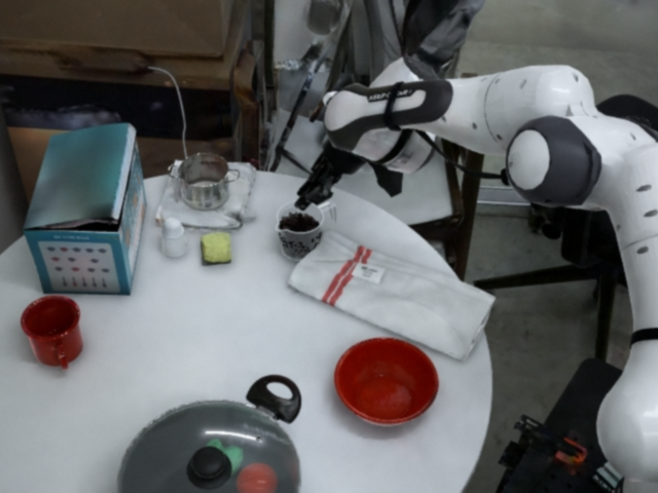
What distance is the white towel @ (326,279) from the camera at? Answer in a sentence.
=> It's roughly 1.63 m from the lens.
Which is farther out, the small steel pot @ (199,193) or the red cup @ (58,343)? Answer in a sentence.
=> My answer is the small steel pot.
Is the spot at (364,228) farther from the camera than the blue box @ (66,205), or is it the other way around? Answer in a sentence.
=> That would be the spot at (364,228).
Check if the spot at (498,252) is closer to camera than the red bowl @ (395,370).
=> No.
what's the real distance the white towel @ (326,279) to the spot at (498,252)
Tell me briefly.
=> 1.23 m
Camera distance of the spot at (370,110)? Tell me briefly.
=> Depth: 1.33 m.
Depth of the spot at (468,317) from the viewer? Tell me briefly.
=> Somewhere near 1.60 m.
Is the spot at (558,479) more than 0.6 m from where the picture was taken?
=> Yes.
